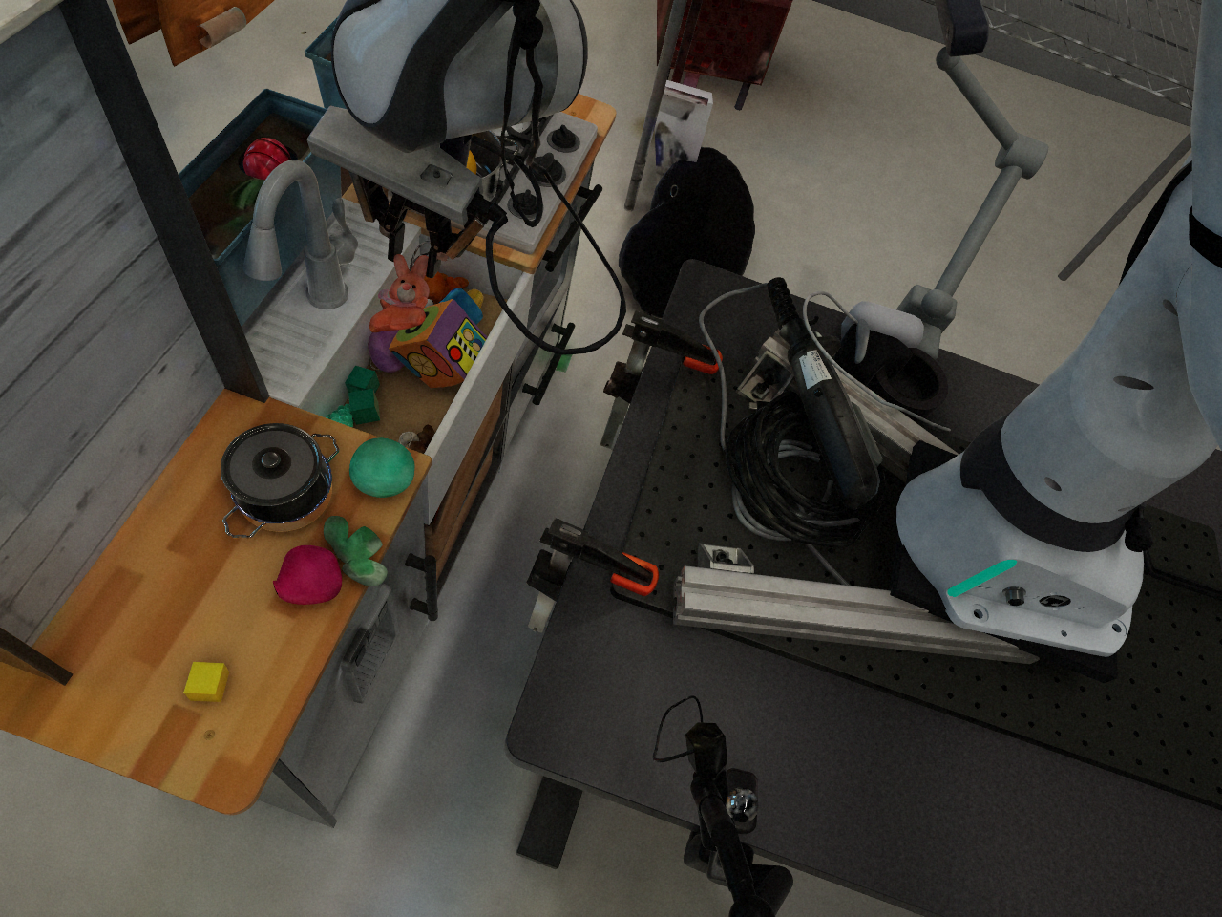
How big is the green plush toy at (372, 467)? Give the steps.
Real size: about 6.7 cm
Opposite edges: (349, 467), (415, 467)
Size in the image = 415 - 349 = 66 px
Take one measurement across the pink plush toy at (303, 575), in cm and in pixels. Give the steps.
Real size: about 5.8 cm
Opposite edges: (278, 575), (341, 575)
Size in the image = 341 - 278 = 63 px
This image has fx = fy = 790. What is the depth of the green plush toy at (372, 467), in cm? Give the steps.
Depth = focal length * real size / size in the image = 790 * 6.7 / 66 = 80.2 cm
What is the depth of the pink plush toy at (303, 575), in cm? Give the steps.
Depth = focal length * real size / size in the image = 790 * 5.8 / 63 = 72.7 cm
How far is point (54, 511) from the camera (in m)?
0.695
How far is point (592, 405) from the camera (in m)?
1.682
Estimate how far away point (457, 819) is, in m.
1.232
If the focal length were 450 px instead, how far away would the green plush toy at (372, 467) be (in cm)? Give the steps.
Depth = focal length * real size / size in the image = 450 * 6.7 / 66 = 45.7 cm
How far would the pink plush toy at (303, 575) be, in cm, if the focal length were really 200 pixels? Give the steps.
Depth = focal length * real size / size in the image = 200 * 5.8 / 63 = 18.4 cm
